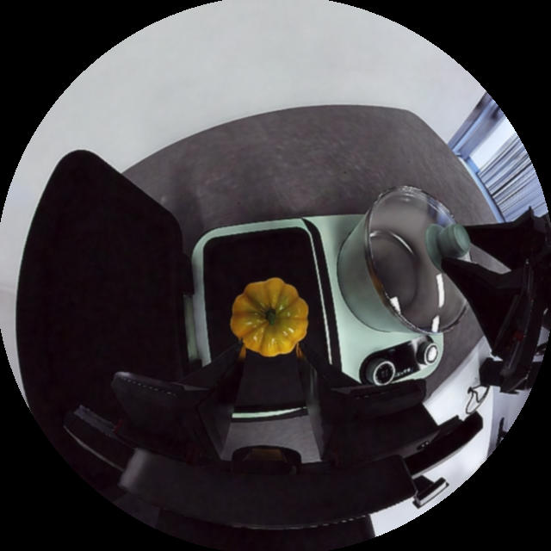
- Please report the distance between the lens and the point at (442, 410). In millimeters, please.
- 221 millimeters
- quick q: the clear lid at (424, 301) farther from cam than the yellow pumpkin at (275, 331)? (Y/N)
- N
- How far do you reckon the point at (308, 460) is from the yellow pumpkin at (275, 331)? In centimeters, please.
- 27.1 centimeters
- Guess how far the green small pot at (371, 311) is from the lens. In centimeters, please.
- 17.4 centimeters
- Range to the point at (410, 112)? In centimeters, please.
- 44.5 centimeters
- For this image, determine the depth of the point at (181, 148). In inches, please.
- 14.3 inches
